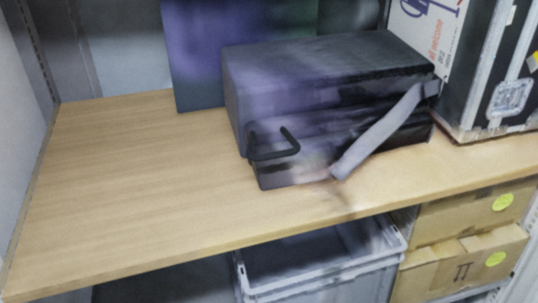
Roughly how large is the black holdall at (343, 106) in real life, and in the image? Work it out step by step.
Physical size ~ 50.2 cm
Edge pixels: (229, 120), (439, 96)
Apparent size = sqrt((439 - 229)**2 + (120 - 96)**2) = 211 px
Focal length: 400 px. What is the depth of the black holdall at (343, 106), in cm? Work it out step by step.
Distance = focal length * physical size / apparent size = 400 * 50.2 / 211 = 95.2 cm
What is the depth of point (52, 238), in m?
0.737
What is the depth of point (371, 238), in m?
1.089
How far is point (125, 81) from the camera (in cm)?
116.7
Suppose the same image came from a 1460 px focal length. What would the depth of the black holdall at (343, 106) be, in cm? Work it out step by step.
Distance = focal length * physical size / apparent size = 1460 * 50.2 / 211 = 347.4 cm
